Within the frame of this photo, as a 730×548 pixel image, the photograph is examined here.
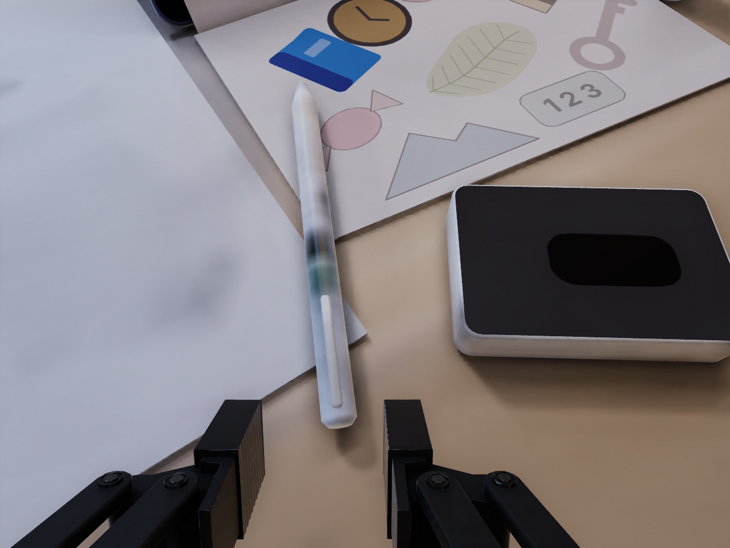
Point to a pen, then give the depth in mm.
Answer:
(311,169), 182 mm

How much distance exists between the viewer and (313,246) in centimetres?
16.5

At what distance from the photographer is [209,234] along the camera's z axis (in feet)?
0.592

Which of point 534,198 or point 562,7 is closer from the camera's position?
point 534,198

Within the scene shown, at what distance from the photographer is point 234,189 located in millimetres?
191

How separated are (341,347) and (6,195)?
0.493 feet

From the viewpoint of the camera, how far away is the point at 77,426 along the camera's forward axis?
14.6 cm

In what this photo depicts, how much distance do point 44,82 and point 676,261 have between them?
0.271 m

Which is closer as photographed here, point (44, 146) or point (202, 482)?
point (202, 482)

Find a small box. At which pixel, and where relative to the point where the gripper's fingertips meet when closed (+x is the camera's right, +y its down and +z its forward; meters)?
(506, 303), offset (0.053, -0.027, 0.044)

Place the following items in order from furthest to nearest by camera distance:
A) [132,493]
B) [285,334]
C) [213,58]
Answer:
[213,58], [285,334], [132,493]

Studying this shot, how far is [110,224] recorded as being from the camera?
0.183 metres

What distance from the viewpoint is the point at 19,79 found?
224 mm

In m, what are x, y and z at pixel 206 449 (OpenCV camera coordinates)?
(-0.028, 0.031, 0.085)

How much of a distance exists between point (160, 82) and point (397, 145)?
0.378 feet

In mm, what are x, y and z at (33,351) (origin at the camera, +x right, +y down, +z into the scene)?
(-109, 25, 158)

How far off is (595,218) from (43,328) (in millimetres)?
191

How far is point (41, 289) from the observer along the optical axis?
16.9 centimetres

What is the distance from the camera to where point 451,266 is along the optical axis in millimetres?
167
